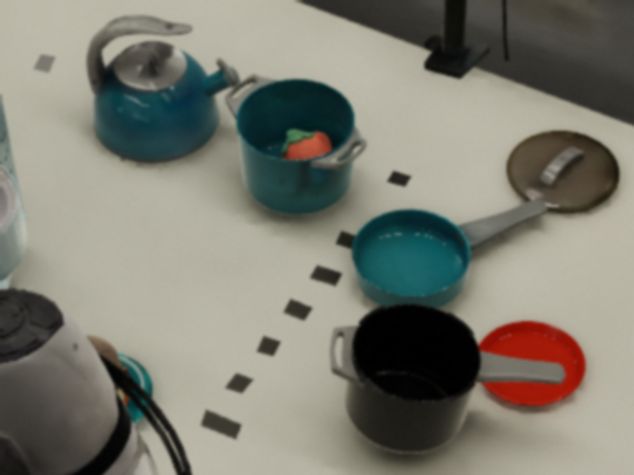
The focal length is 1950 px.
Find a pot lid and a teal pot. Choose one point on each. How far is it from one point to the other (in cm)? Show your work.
Pot lid: pixel (583, 164), depth ≈ 193.3 cm
Teal pot: pixel (282, 103), depth ≈ 190.1 cm
Gap across the image ≈ 30.0 cm
Depth gap = 193.3 - 190.1 = 3.2 cm
Total distance = sqrt(gap across the image^2 + depth gap^2) = sqrt(30.0^2 + 3.2^2) = 30.2 cm
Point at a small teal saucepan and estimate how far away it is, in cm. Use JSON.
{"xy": [427, 252], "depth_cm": 185.7}
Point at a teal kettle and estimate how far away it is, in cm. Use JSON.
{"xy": [164, 138], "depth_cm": 189.4}
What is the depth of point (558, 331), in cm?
180.0
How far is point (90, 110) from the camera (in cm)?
195.6
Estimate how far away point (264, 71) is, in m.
2.005
